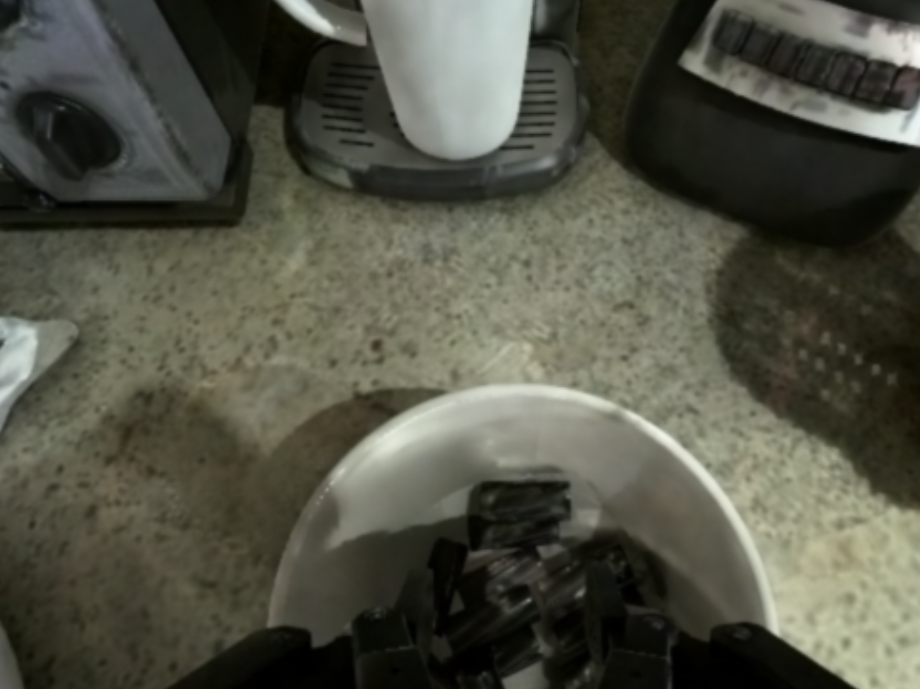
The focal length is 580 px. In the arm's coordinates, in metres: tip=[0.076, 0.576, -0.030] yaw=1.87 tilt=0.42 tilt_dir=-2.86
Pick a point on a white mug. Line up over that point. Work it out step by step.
White mug: at (453, 90)
Going straight down, the gripper lands at: (508, 599)
Error right in the image: about -0.026 m
Error up in the image: about 0.217 m
Image right, in the arm's axes = (cos(yaw), sin(yaw)) = (cos(1.87), sin(1.87)) = (-0.295, 0.956)
Image up, in the arm's axes = (-sin(yaw), cos(yaw)) = (-0.956, -0.295)
Move = error right * image right + error up * image up = -0.026 * (-0.295, 0.956) + 0.217 * (-0.956, -0.295) = (-0.200, -0.089) m
New position = tip + move = (0.076, 0.576) + (-0.200, -0.089) = (-0.124, 0.487) m
Distance to move = sqrt((-0.200)^2 + (-0.089)^2) = 0.219 m
Already lined up (within 0.02 m)? 0.219 >= 0.02, so no
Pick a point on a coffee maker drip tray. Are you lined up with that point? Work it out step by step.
Coffee maker drip tray: at (371, 115)
Going straight down, the gripper lands at: (508, 599)
Error right in the image: about -0.078 m
Error up in the image: about 0.254 m
Image right, in the arm's axes = (cos(yaw), sin(yaw)) = (cos(1.87), sin(1.87)) = (-0.295, 0.956)
Image up, in the arm's axes = (-sin(yaw), cos(yaw)) = (-0.956, -0.295)
Move = error right * image right + error up * image up = -0.078 * (-0.295, 0.956) + 0.254 * (-0.956, -0.295) = (-0.220, -0.149) m
New position = tip + move = (0.076, 0.576) + (-0.220, -0.149) = (-0.144, 0.427) m
Distance to move = sqrt((-0.220)^2 + (-0.149)^2) = 0.266 m
Lined up (within 0.02 m)? 0.266 >= 0.02, so no
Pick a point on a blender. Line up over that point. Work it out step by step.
Blender: at (838, 58)
Going straight down, the gripper lands at: (508, 599)
Error right in the image: about 0.140 m
Error up in the image: about 0.219 m
Image right, in the arm's axes = (cos(yaw), sin(yaw)) = (cos(1.87), sin(1.87)) = (-0.295, 0.956)
Image up, in the arm's axes = (-sin(yaw), cos(yaw)) = (-0.956, -0.295)
Move = error right * image right + error up * image up = 0.140 * (-0.295, 0.956) + 0.219 * (-0.956, -0.295) = (-0.251, 0.069) m
New position = tip + move = (0.076, 0.576) + (-0.251, 0.069) = (-0.175, 0.645) m
Distance to move = sqrt((-0.251)^2 + 0.069^2) = 0.260 m
Already lined up (within 0.02 m)? 0.260 >= 0.02, so no
